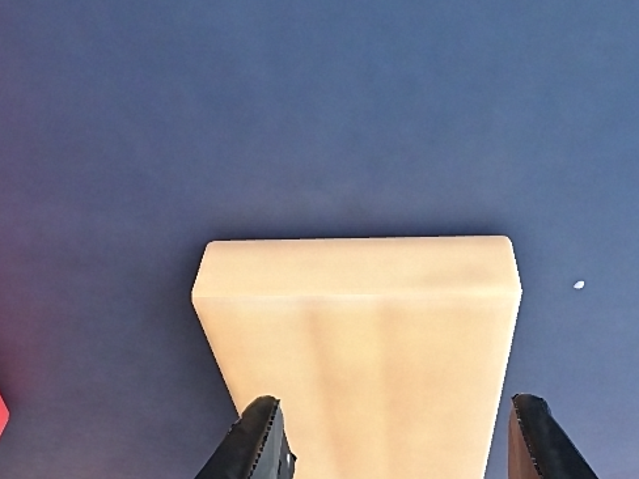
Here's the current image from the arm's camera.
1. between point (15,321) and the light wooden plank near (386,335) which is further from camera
Point (15,321).
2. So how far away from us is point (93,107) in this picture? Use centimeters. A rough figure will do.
10 centimeters.
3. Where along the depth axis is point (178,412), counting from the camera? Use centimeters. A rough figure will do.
18 centimeters.
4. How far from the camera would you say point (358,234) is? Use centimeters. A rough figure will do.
12 centimeters.
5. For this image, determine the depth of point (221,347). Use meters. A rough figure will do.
0.12 meters.
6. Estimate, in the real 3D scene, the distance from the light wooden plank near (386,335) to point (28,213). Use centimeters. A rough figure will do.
8 centimeters.
